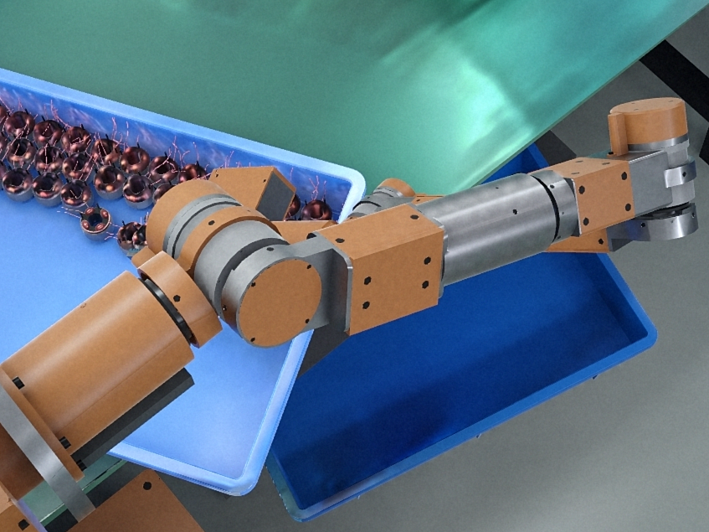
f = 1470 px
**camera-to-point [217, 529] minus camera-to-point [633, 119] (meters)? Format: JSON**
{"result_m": 1.08}

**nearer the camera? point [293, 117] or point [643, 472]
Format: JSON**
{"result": "point [293, 117]"}

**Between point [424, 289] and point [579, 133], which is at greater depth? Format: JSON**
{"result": "point [579, 133]"}

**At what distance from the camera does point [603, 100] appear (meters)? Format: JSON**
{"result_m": 2.59}

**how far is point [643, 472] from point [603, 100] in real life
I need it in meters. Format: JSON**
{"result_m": 0.68}

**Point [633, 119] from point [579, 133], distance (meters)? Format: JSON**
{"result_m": 1.37}

